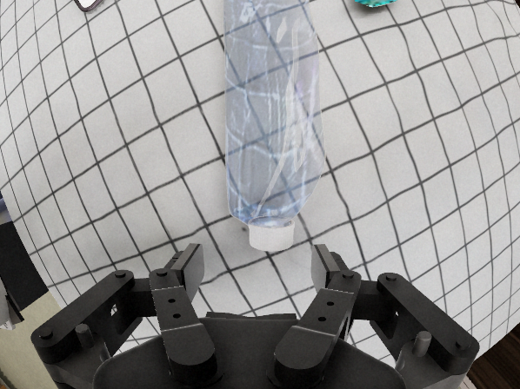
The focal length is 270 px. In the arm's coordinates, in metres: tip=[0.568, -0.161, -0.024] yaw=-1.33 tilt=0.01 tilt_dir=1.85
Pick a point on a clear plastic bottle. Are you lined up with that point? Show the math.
Clear plastic bottle: pixel (271, 127)
Going straight down, the gripper lands at: (258, 245)
Error right in the image ≈ 0.008 m
Error up in the image ≈ 0.078 m
Image right, in the arm's axes = (cos(yaw), sin(yaw)) = (cos(-1.33), sin(-1.33)) = (0.238, -0.971)
Image up, in the arm's axes = (-sin(yaw), cos(yaw)) = (0.971, 0.238)
Move = error right × image right + error up × image up = 0.008 × (0.238, -0.971) + 0.078 × (0.971, 0.238) = (0.078, 0.011) m
New position = tip + move = (0.568, -0.161) + (0.078, 0.011) = (0.646, -0.150) m
Distance to move = √(0.078² + 0.011²) = 0.079 m
Lined up (within 0.02 m)? 0.079 ≥ 0.02, so no
